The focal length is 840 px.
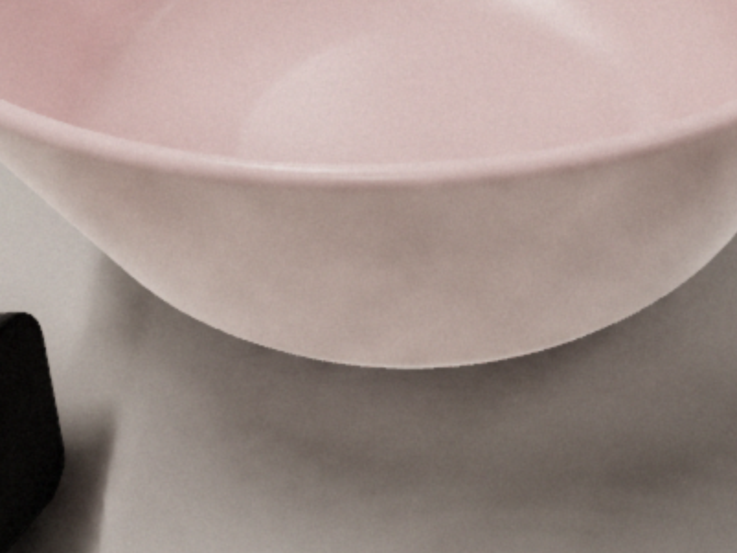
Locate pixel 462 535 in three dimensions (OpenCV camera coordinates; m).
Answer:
(0.010, 0.028, 0.090)

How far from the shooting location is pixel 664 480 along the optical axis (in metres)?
0.091

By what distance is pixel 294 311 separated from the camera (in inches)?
3.18

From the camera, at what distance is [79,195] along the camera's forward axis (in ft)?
0.238

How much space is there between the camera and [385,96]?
136mm

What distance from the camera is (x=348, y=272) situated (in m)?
0.070

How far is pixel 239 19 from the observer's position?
0.479 ft

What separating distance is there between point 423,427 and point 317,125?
5.5 centimetres

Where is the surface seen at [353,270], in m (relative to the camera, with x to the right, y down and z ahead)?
(-0.001, 0.000, 0.070)

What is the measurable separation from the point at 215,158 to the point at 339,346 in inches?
1.28

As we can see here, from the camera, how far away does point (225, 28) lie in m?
0.144

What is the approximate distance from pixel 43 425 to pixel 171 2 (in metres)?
0.075

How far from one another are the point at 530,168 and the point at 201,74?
0.306 feet

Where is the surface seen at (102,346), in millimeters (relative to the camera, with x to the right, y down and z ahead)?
(-34, 9, 113)

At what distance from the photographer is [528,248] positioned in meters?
0.067

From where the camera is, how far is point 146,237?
7.5cm
